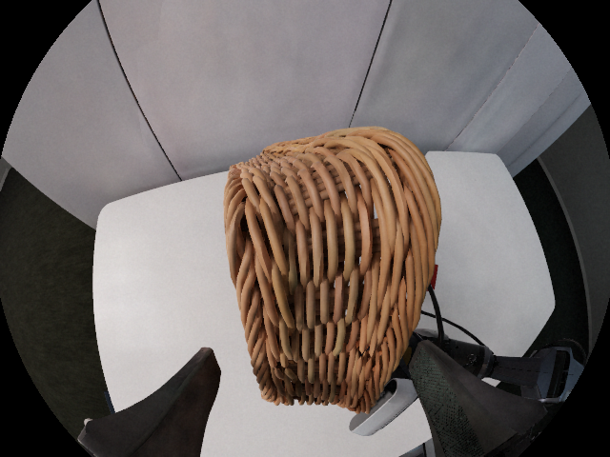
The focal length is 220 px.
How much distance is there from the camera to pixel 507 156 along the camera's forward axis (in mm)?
730

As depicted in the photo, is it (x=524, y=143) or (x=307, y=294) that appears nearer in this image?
(x=307, y=294)

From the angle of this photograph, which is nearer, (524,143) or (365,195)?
(365,195)

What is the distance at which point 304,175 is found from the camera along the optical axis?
0.074 metres

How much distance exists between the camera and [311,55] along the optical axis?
0.256 meters

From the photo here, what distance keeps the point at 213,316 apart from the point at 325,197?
340mm

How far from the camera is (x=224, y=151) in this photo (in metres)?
0.408

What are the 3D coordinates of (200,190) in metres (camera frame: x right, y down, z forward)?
(-0.218, -0.079, 0.410)

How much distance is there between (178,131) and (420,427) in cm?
75.5

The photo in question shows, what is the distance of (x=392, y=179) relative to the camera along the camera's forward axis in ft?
0.205

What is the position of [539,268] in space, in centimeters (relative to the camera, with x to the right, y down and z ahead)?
(86.1, 14.5, 43.7)

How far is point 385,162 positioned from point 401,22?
0.356m

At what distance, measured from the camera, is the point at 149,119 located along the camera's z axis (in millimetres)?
268

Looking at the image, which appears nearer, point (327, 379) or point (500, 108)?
point (327, 379)

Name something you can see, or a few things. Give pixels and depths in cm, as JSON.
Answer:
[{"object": "brown wicker basket", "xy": [263, 203], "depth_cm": 7.0}]

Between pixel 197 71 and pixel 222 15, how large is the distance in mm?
95

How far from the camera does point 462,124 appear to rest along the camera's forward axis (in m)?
0.467

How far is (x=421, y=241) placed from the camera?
0.060 meters
